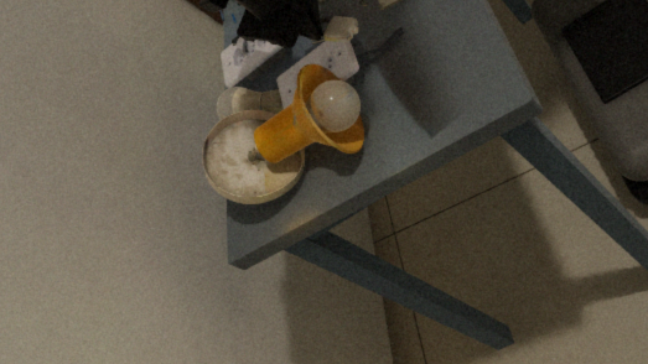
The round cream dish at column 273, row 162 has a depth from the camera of 0.912 m.
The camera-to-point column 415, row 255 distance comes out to 1.639 m.
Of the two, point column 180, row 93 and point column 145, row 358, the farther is point column 180, row 93.
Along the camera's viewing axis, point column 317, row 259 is 1.018 m out.
